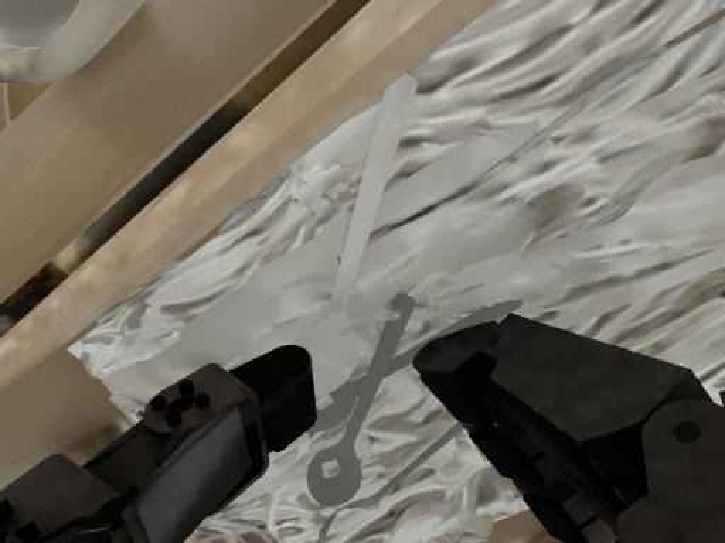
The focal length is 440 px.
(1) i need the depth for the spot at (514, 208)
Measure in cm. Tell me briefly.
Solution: 15.2cm from the camera.
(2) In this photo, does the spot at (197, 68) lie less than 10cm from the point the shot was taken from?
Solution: Yes.
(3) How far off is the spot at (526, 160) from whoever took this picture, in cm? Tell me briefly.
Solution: Maybe 13.6cm.
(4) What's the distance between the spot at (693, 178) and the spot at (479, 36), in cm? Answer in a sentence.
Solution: They're about 8.1cm apart.
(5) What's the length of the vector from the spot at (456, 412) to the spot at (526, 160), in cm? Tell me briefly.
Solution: About 8.2cm, straight-line.
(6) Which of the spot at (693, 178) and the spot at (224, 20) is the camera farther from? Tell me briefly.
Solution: the spot at (693, 178)
